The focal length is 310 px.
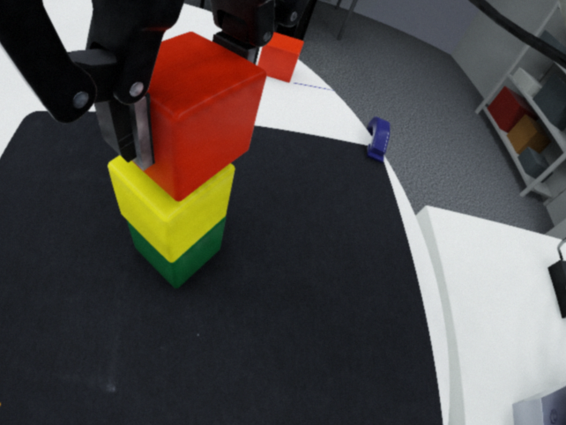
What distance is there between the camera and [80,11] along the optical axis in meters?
0.43

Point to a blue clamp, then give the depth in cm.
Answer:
(381, 133), 35.4 cm

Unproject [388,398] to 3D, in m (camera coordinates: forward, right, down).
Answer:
(0.205, 0.083, 0.145)

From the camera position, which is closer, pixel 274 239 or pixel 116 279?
pixel 116 279

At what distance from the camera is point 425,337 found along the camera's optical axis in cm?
24.4

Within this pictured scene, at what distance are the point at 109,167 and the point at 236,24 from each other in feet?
0.31

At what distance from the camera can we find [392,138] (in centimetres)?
176.5

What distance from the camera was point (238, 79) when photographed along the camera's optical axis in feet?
0.36

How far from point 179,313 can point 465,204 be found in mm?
1842

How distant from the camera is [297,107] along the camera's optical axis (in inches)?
14.89

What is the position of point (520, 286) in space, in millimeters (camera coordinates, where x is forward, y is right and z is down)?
(316, 308, 91)

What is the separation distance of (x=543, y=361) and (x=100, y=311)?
47.2cm

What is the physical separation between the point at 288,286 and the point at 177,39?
0.19m

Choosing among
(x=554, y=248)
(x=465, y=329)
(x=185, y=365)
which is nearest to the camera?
(x=185, y=365)

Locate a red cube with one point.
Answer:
[208, 124]

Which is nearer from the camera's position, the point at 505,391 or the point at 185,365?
the point at 185,365

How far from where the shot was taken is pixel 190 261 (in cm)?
20.0

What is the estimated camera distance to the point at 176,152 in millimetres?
105

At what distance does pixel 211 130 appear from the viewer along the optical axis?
0.375 ft
